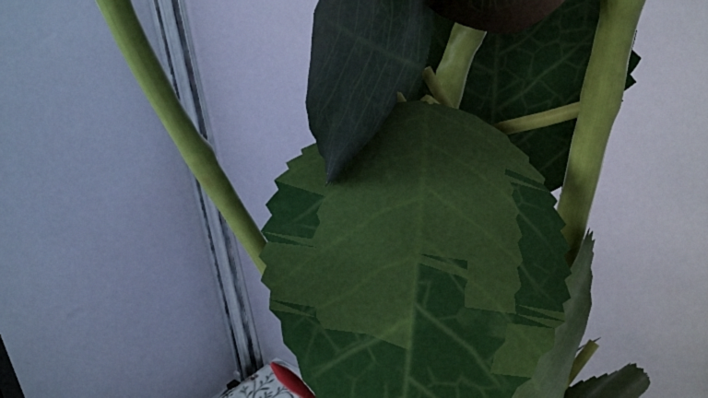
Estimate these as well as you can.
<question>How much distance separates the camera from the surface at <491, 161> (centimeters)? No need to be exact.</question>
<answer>8 cm</answer>
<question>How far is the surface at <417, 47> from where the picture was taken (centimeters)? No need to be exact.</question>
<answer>9 cm</answer>
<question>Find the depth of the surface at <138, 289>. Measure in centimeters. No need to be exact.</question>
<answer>84 cm</answer>
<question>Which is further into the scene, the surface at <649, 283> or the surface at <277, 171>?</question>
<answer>the surface at <277, 171></answer>
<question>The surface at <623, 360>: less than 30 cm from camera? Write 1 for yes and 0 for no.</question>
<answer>0</answer>
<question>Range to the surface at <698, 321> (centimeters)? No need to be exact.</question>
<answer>51 cm</answer>
